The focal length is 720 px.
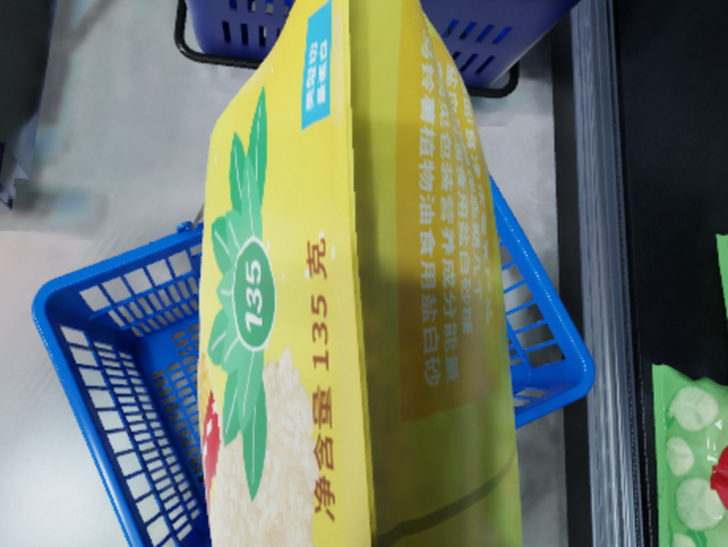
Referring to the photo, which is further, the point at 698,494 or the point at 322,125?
the point at 698,494

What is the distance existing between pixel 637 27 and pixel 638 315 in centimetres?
28.3

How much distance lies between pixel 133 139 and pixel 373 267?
0.754 meters

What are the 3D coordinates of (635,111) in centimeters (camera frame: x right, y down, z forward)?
(25.2, -15.1, 68.1)

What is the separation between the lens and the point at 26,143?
74.6 cm

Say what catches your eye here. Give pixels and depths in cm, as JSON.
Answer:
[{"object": "large yellow chip bag", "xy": [384, 220], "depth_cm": 10.9}, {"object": "light blue shopping basket", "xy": [52, 312], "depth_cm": 57.0}]

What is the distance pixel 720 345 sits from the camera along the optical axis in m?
0.639

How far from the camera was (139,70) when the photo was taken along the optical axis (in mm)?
818

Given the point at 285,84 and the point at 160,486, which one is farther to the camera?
the point at 160,486

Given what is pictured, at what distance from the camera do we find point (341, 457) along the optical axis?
100mm

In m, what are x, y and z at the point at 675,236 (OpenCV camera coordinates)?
(0.278, -0.033, 0.657)

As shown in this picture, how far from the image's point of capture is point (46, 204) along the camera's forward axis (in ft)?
2.502

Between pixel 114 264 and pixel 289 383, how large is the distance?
1.639 ft

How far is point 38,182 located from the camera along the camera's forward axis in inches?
30.19

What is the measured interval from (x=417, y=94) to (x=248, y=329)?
0.163ft

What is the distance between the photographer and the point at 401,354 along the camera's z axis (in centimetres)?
11.1

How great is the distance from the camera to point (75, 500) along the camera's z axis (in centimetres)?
69.9

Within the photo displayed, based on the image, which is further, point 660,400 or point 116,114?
point 116,114
